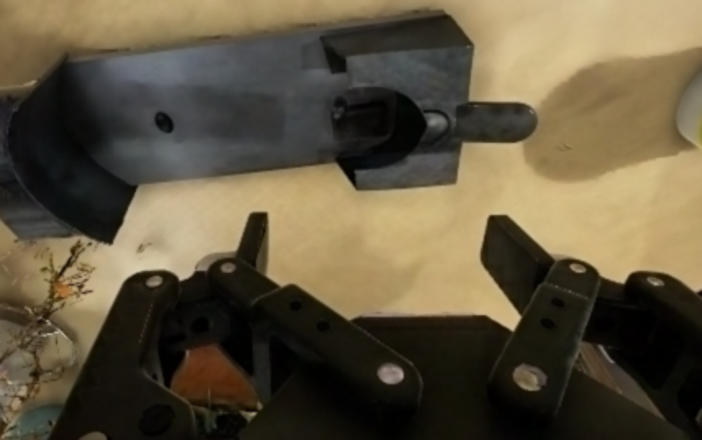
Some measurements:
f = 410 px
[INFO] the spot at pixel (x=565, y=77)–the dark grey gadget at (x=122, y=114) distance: 298 millimeters
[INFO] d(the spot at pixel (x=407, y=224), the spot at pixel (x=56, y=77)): 273 millimeters
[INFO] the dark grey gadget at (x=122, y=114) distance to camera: 259 millimeters
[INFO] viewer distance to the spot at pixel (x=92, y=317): 404 millimeters
